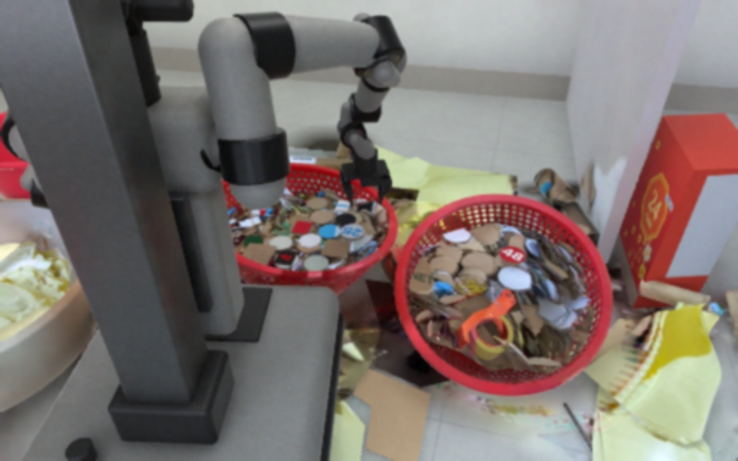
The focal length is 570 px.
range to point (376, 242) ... 1.36 m.
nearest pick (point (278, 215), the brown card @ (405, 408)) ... The brown card @ (405, 408).
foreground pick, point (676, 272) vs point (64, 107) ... Point (64, 107).
